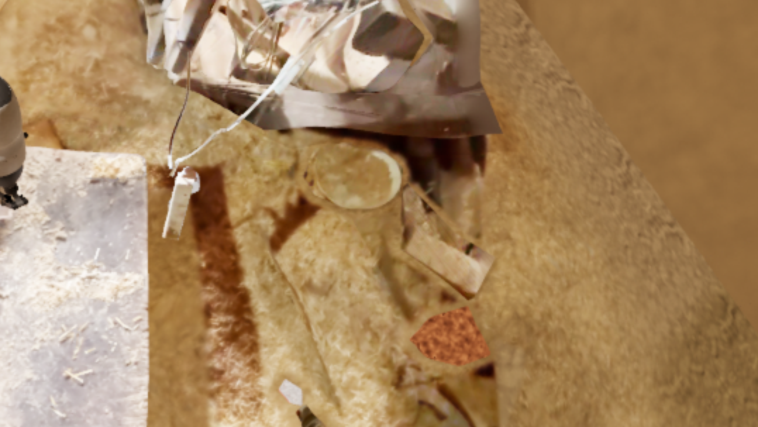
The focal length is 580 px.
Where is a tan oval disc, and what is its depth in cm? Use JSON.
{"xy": [334, 168], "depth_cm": 150.2}
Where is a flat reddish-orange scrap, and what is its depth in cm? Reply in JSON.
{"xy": [460, 348], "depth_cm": 133.7}
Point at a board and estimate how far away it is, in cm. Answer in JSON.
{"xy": [423, 241], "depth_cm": 143.3}
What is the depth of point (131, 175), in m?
1.24
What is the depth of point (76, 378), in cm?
105.5
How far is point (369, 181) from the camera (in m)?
1.50
